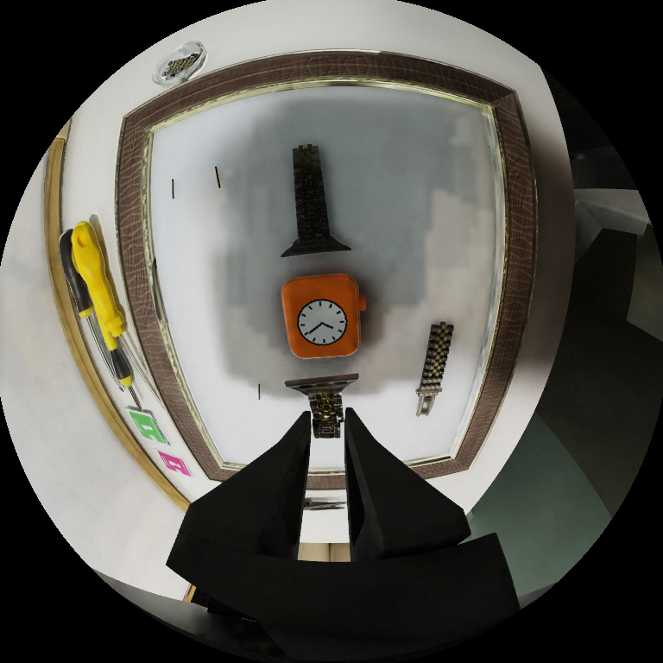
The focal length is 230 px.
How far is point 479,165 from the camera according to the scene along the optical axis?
84mm

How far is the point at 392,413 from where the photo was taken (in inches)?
5.56

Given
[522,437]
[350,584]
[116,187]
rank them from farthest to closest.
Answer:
[522,437] > [116,187] > [350,584]

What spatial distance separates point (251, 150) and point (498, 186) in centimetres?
12.9

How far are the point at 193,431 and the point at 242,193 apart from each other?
163mm

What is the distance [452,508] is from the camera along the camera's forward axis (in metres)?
0.034

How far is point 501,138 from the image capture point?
2.82 inches

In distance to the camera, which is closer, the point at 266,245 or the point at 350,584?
the point at 350,584

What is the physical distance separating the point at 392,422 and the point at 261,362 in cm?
9.3

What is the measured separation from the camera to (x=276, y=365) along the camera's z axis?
0.127 m

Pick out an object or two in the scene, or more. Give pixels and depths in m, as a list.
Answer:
- orange watch [324,308]: 0.102 m
- yellow screwdriver [85,236]: 0.083 m
- green wipe packet [146,430]: 0.164 m
- watch band [330,401]: 0.101 m

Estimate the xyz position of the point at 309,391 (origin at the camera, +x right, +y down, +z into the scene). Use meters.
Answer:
(-0.010, 0.026, 0.098)

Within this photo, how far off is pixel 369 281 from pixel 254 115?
0.351 feet

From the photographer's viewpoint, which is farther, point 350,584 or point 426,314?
point 426,314

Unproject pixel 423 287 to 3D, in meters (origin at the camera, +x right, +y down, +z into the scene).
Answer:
(0.047, -0.022, 0.111)

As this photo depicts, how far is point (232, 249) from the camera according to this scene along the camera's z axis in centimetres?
10.3

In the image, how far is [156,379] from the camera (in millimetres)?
127

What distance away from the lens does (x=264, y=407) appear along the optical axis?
0.139 metres
